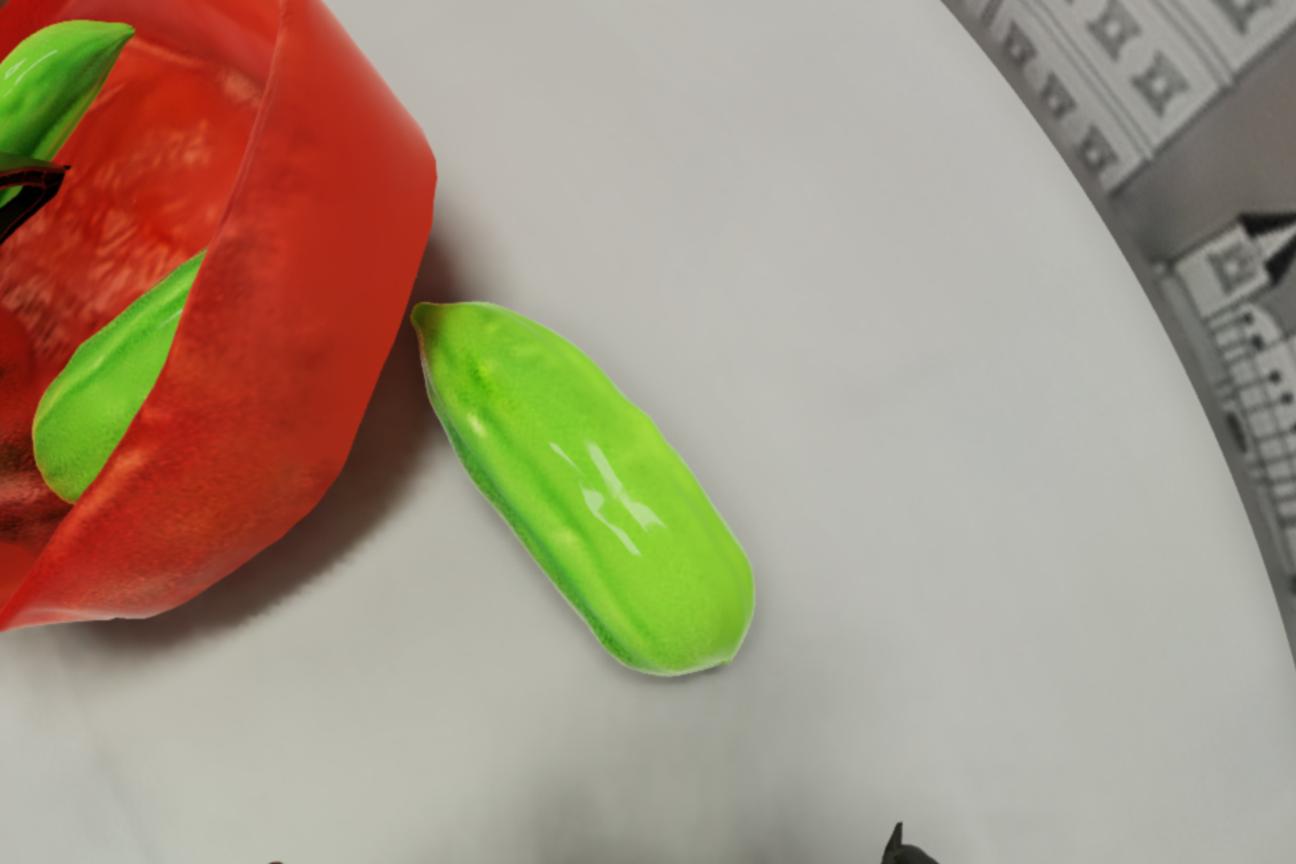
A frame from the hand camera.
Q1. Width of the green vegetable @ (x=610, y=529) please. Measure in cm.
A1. 4.4 cm

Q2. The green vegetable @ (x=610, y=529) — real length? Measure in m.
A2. 0.117 m

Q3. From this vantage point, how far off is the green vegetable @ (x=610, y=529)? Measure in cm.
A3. 17.3 cm

